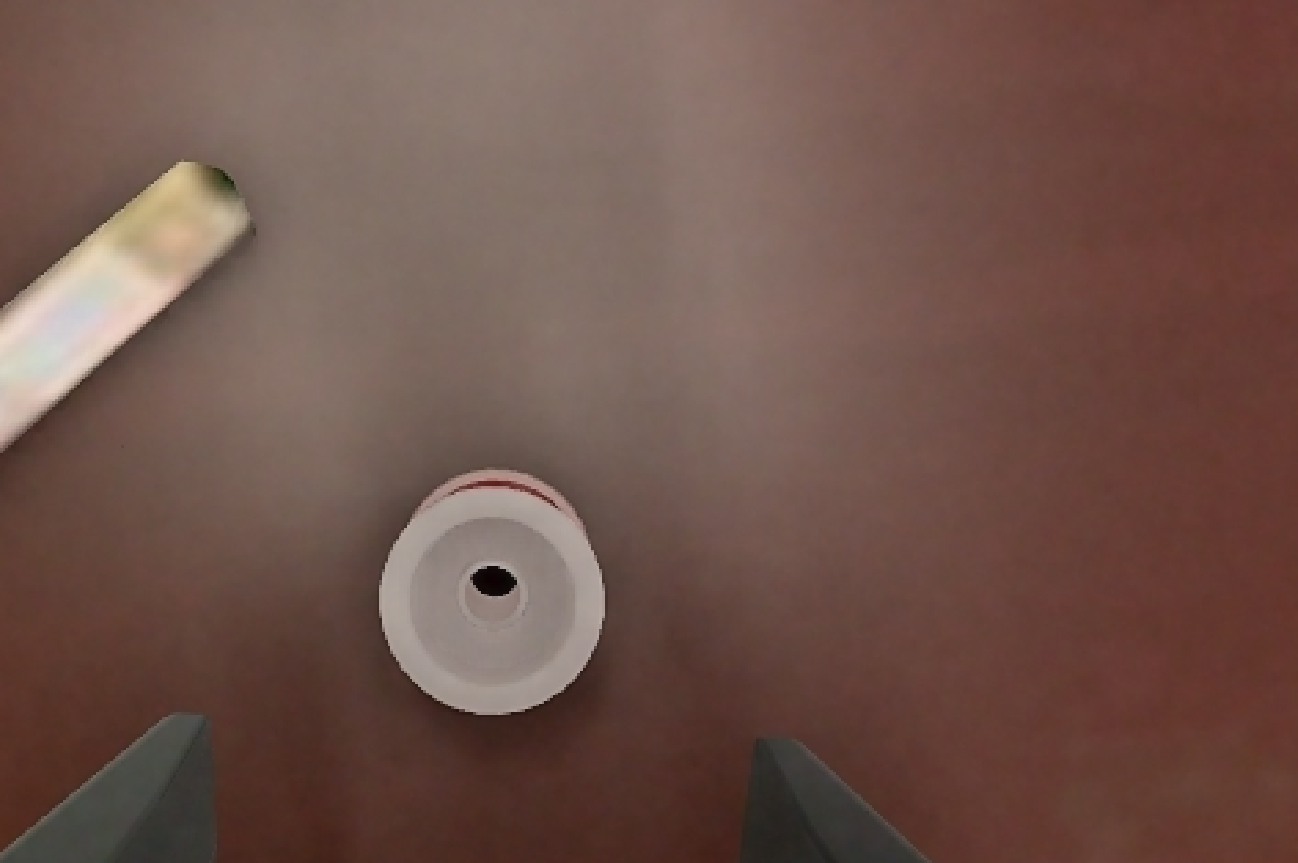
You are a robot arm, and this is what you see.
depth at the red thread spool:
16.1 cm
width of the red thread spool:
2.2 cm
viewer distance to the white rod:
17.9 cm
